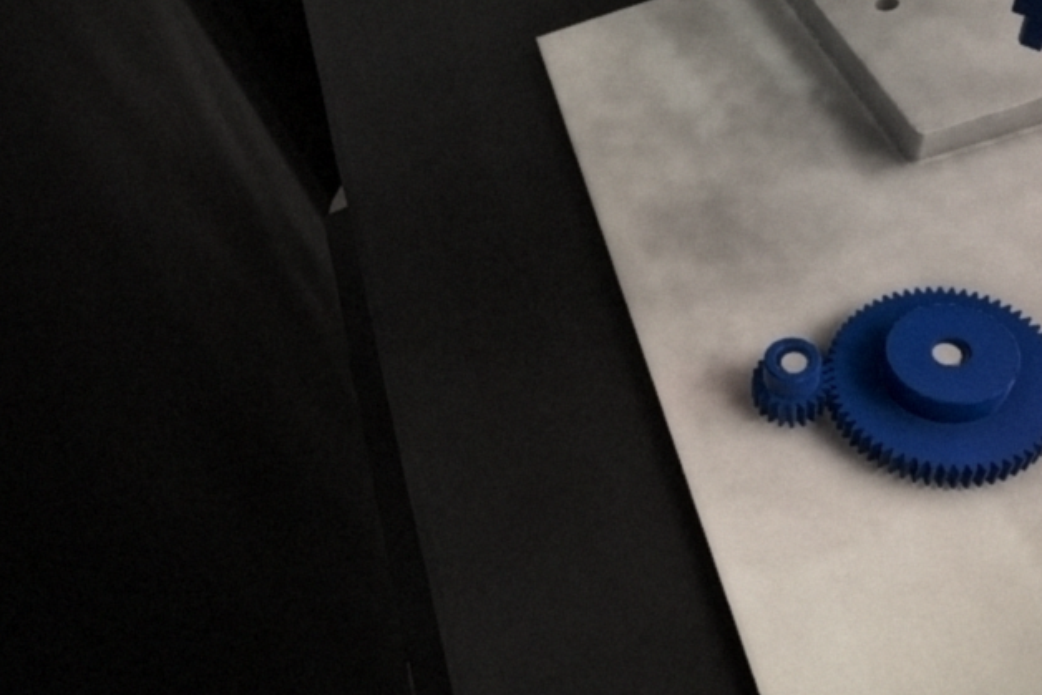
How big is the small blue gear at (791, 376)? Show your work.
True size ~ 2.7 cm
Opposite edges: (784, 424), (798, 338)
Size in pixels = sqrt((798 - 784)**2 + (424 - 338)**2) = 87 px
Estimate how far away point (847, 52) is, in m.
0.302
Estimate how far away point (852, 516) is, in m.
0.212
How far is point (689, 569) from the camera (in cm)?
22.0
